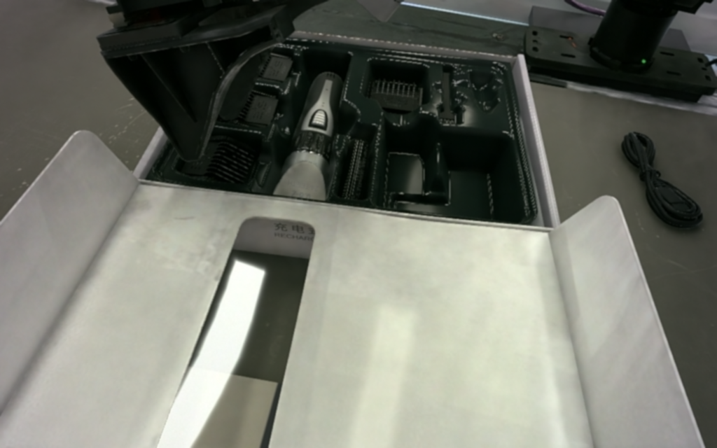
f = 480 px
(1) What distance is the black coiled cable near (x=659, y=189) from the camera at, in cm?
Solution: 40.9 cm
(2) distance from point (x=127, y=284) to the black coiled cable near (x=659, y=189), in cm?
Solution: 41.1 cm
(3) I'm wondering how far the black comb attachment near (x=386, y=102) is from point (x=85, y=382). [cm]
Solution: 29.8 cm
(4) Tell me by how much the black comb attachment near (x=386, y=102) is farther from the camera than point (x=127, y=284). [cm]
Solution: 15.6 cm
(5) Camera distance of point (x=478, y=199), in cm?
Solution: 37.8 cm
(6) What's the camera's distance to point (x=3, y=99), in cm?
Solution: 44.6 cm
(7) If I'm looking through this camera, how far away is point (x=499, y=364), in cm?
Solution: 23.8 cm
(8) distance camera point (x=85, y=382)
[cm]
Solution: 21.9 cm
